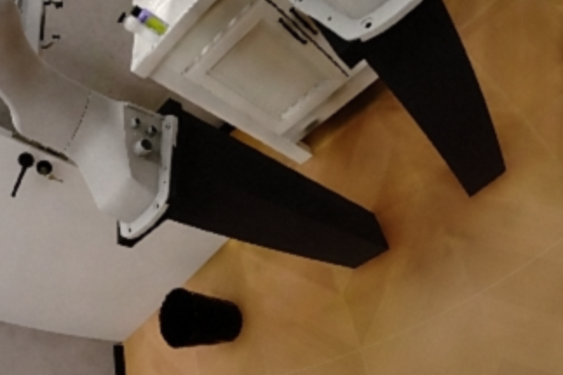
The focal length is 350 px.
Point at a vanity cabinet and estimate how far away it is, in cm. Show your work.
Position in the image: (248, 74)
Endpoints: (233, 106), (304, 34)
Apparent size = √((304 - 233)² + (106 - 34)²) = 101 px
Physical size ≈ 31.8 cm
Depth = focal length × physical size / apparent size = 350 × 31.8 / 101 = 110.2 cm
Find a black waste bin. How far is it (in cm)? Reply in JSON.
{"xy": [189, 325], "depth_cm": 134.1}
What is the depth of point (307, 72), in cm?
109.5
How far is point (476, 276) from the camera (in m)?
0.79
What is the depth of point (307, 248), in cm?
86.4
